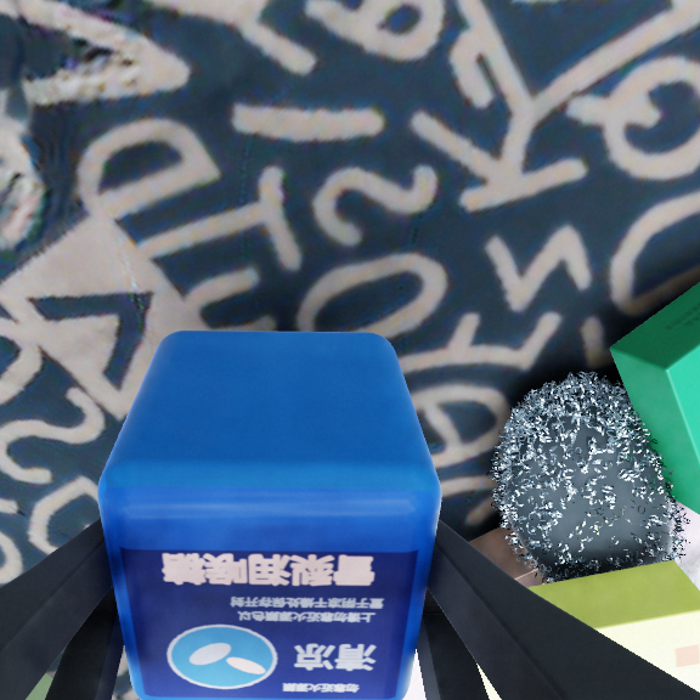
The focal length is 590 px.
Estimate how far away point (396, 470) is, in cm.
8.6
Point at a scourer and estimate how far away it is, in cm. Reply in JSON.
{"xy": [610, 496], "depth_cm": 16.3}
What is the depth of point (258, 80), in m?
0.14
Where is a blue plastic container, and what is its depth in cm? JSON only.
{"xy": [229, 485], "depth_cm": 8.5}
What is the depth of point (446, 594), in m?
0.09
